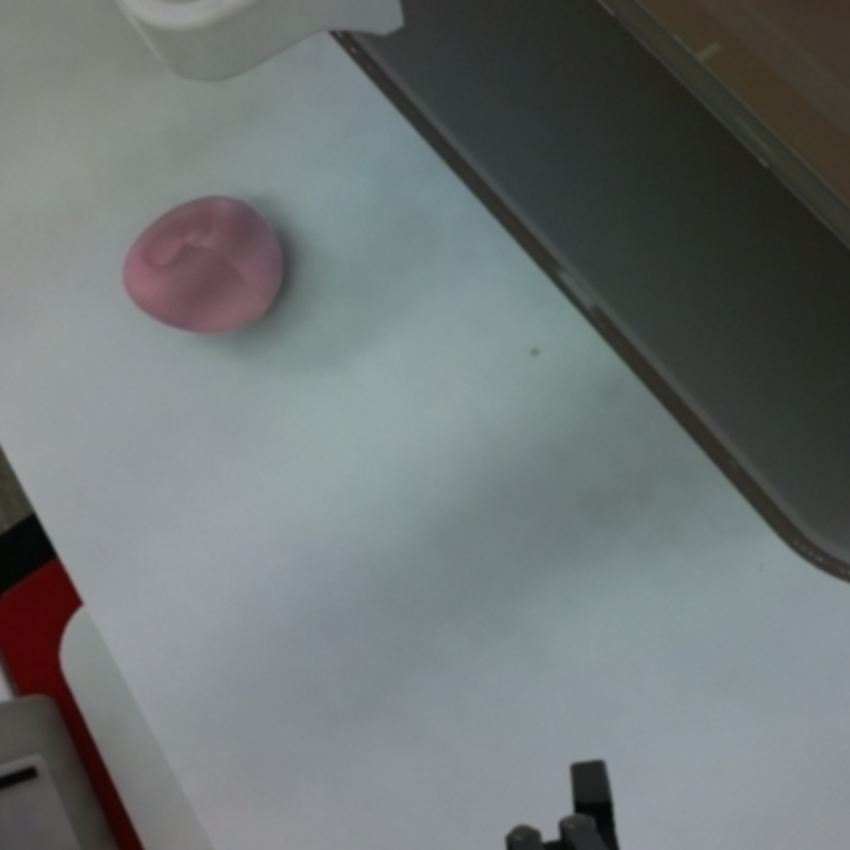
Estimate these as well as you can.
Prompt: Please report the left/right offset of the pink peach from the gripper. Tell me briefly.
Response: Estimate: 18 cm left.

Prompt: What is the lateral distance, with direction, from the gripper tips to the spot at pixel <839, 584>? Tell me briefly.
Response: That's 8 cm right.

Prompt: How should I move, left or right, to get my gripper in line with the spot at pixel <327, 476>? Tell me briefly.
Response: My answer: left.

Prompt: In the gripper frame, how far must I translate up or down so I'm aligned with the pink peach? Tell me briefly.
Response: I'd say 16 cm up.

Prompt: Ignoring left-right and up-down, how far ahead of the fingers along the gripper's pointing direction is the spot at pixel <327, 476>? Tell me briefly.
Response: Estimated 17 cm.

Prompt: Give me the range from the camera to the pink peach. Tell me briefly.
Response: Depth: 33 cm.

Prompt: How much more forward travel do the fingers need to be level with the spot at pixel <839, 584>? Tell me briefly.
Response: About 15 cm along the axis.

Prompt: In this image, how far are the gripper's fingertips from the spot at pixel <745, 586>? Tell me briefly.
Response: Something like 16 cm.

